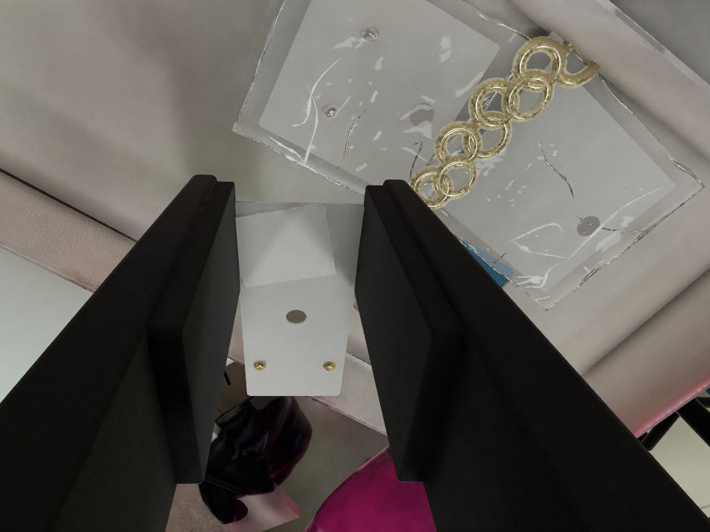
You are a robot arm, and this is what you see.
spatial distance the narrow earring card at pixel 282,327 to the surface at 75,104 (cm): 9.5
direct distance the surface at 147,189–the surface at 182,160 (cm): 1.6
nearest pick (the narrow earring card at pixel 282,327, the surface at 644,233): narrow earring card at pixel 282,327
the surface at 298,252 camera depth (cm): 7.8
